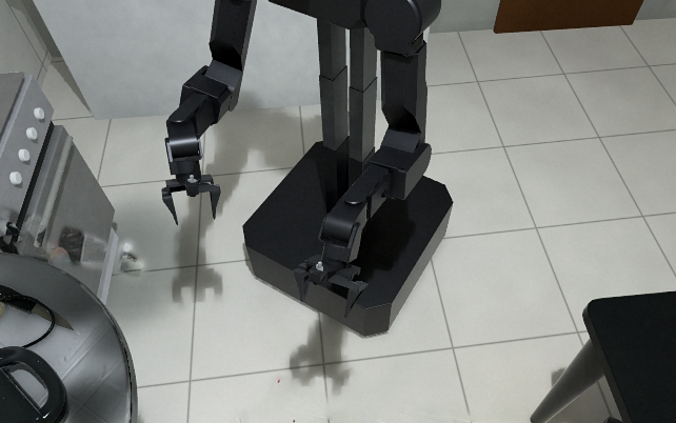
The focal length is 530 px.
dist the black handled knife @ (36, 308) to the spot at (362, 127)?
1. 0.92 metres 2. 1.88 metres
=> 1. 0.92 metres
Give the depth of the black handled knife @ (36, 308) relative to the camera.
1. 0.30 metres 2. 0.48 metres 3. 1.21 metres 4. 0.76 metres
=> 3. 1.21 metres
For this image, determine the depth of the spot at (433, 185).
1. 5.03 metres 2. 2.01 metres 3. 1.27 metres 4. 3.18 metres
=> 2. 2.01 metres
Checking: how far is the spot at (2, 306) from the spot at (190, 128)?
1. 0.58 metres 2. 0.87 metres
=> 1. 0.58 metres
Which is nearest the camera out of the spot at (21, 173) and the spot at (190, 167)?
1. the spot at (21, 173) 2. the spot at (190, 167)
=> 2. the spot at (190, 167)
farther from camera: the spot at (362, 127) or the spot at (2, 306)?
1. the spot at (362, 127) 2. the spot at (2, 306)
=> 1. the spot at (362, 127)
